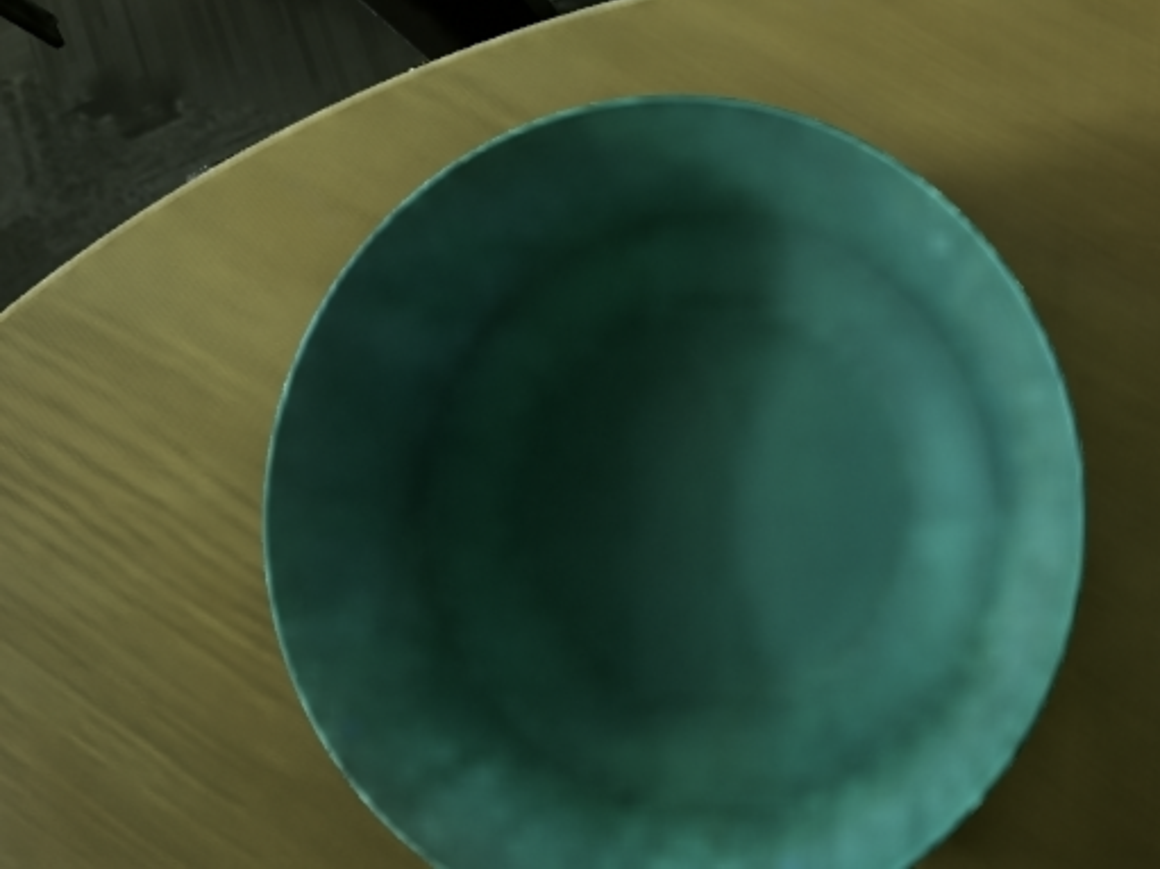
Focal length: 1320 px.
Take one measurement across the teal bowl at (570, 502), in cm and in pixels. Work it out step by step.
True size ≈ 17.2 cm
Edges: (266, 482), (1087, 482)
Apparent size = 1087 - 266 = 821 px
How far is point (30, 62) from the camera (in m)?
1.240
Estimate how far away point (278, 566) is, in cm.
27.7
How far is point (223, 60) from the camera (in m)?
1.206
